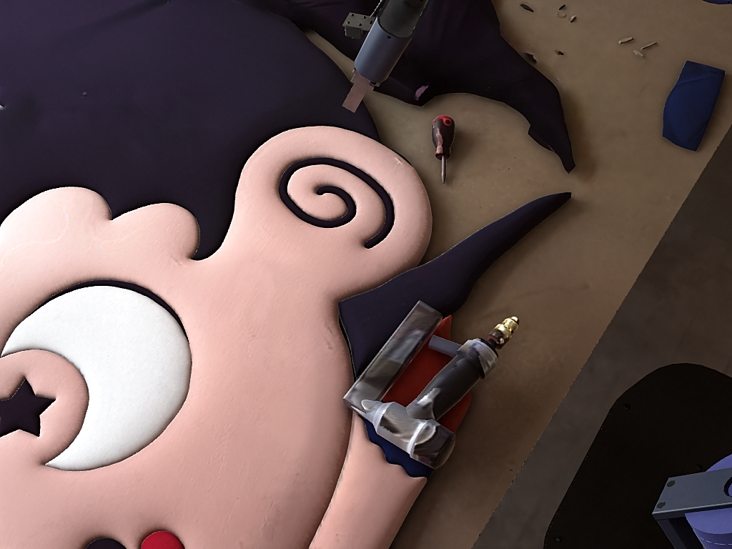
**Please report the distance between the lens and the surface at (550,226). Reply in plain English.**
The depth is 1.55 metres.

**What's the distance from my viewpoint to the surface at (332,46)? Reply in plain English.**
Estimated at 1.71 metres.

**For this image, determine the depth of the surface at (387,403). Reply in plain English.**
Roughly 1.37 metres.

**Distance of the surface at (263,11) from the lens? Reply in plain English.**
That's 1.72 metres.

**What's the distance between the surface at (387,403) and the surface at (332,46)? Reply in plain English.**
About 0.61 metres.

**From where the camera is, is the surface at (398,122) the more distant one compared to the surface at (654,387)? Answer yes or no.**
No.

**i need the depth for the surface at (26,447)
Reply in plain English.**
About 1.39 metres.

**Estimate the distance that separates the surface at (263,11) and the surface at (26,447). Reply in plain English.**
~0.74 metres

